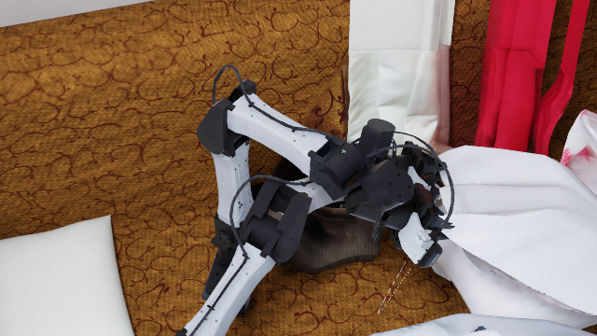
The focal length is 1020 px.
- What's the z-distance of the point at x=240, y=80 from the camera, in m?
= 1.77
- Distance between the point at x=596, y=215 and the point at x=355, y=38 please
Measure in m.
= 0.62
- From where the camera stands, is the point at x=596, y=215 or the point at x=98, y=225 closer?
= point at x=596, y=215
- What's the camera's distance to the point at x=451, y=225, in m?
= 1.75
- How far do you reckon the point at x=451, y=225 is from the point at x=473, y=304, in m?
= 0.40
